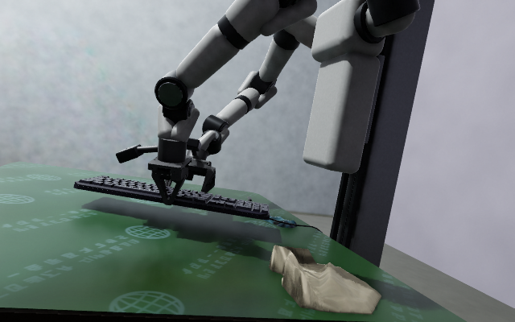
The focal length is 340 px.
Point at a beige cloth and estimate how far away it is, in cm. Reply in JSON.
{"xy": [297, 273], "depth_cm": 50.6}
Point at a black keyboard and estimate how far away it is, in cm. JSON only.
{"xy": [183, 196], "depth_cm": 76.9}
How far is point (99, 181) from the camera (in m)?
0.768
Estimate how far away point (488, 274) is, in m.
1.945
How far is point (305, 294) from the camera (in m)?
0.476
